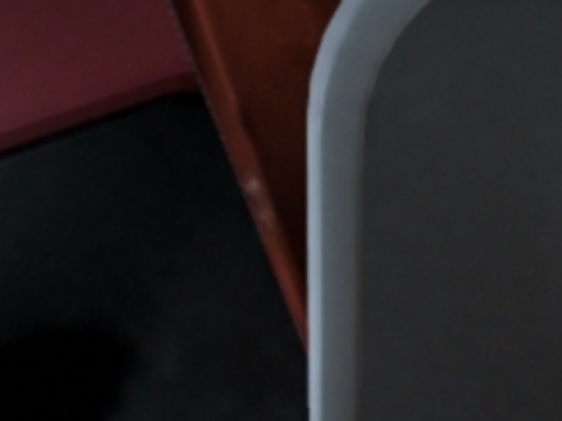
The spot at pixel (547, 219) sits 10.9 inches from the camera.
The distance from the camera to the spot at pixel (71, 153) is 37.1 inches.
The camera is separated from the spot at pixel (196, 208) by 38.3 inches.
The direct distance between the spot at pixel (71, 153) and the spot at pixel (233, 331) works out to 11.1 inches.
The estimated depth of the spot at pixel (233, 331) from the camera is 40.5 inches.
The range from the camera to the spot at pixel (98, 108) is 39.1 inches.
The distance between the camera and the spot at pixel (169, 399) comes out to 41.5 inches.
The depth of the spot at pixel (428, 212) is 10.7 inches.
